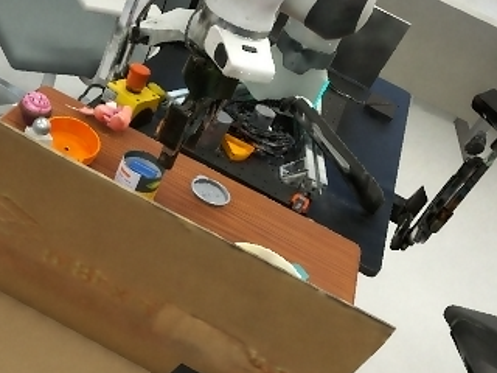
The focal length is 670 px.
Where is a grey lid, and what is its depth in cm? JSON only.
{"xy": [210, 187], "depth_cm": 108.0}
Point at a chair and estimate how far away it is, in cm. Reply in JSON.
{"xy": [73, 22], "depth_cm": 202.5}
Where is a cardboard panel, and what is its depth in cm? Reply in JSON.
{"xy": [118, 311], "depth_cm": 85.4}
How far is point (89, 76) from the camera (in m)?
1.912
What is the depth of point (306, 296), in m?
0.711
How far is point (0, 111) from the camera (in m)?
2.138
